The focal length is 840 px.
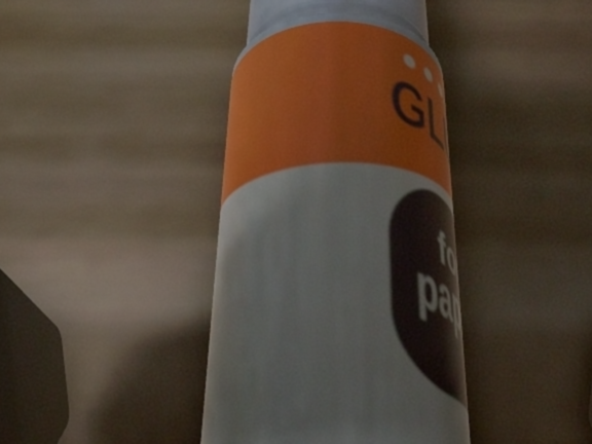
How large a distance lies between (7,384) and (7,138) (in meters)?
0.056

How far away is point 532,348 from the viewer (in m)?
0.106

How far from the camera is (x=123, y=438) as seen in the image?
4.03 inches

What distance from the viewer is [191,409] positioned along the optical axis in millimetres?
104

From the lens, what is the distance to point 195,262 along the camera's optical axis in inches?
4.49

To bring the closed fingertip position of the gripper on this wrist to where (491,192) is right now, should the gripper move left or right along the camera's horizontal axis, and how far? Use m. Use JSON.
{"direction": "right", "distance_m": 0.024}

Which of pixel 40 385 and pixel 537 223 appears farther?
pixel 537 223

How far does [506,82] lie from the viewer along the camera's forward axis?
12.7 cm

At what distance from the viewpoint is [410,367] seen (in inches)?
3.07

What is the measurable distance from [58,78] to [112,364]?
4.8cm

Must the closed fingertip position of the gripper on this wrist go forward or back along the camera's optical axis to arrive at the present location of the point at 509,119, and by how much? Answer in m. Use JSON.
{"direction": "forward", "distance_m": 0.029}

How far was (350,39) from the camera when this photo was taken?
0.314 ft

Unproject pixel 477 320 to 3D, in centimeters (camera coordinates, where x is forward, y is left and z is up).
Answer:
(10.8, -2.4, -1.3)

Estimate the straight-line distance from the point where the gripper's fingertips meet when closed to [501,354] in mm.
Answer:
25

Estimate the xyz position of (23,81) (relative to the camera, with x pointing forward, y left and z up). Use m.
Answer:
(0.130, 0.042, 0.022)

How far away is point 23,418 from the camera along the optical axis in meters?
0.083

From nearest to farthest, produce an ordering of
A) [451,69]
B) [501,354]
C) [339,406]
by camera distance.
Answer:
1. [339,406]
2. [501,354]
3. [451,69]

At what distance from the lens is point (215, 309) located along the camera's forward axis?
0.089 meters

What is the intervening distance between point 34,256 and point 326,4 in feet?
0.170

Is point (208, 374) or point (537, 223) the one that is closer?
point (208, 374)

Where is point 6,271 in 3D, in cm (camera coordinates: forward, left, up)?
(11.4, 3.9, -0.7)

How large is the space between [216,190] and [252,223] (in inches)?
1.29

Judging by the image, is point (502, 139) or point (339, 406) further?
point (502, 139)

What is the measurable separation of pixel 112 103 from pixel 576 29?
0.242 ft

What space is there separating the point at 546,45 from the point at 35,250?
3.26 inches

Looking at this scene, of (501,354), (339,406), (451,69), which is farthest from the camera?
(451,69)

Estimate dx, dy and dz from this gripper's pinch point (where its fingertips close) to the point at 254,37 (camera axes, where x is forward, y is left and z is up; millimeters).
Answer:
(11, 9, 40)
